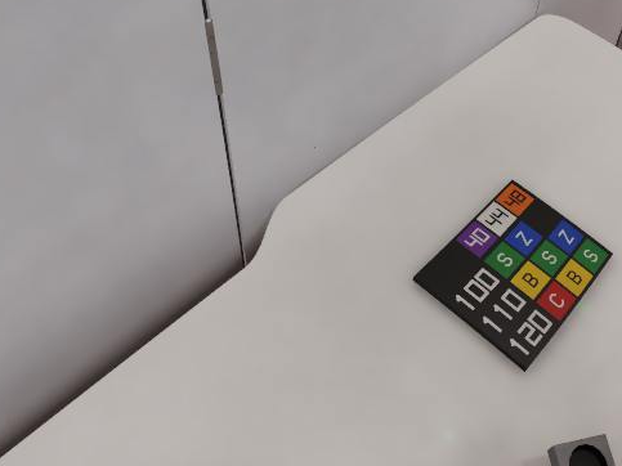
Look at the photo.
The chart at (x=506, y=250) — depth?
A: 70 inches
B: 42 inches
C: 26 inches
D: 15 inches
D
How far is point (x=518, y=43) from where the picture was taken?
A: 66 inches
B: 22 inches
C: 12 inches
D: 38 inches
B
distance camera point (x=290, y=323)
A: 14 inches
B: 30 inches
A
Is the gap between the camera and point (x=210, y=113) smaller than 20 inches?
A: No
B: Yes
B
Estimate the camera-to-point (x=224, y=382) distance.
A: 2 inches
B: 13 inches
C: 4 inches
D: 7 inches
B
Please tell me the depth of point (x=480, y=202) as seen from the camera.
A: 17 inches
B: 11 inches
A
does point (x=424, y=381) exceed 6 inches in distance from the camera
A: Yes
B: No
A
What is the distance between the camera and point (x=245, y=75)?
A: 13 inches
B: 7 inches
A
